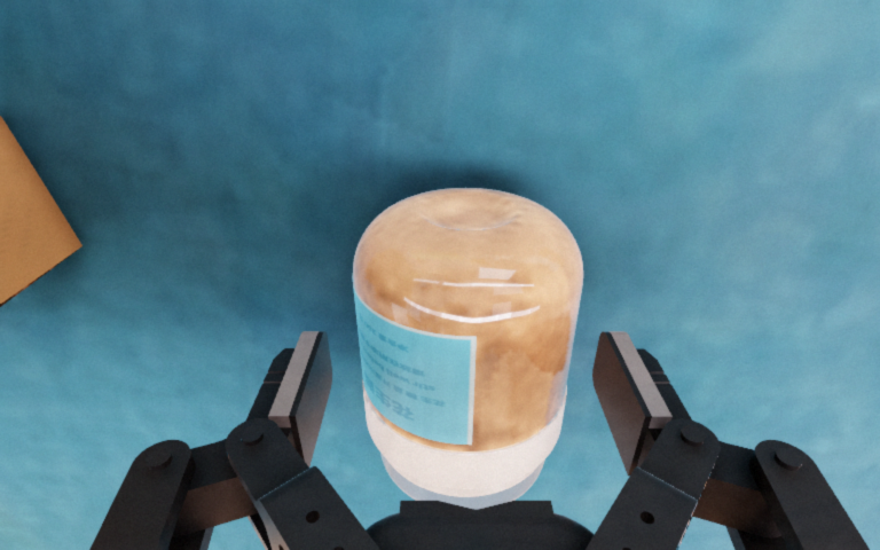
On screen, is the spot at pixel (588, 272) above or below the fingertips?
above
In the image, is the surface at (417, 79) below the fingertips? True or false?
false
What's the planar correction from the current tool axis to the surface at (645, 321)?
3.2 inches right / 0.8 inches down
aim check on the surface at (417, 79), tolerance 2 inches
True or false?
false
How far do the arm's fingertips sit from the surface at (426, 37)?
roughly 3.9 inches
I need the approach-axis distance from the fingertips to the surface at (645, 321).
roughly 1.6 inches
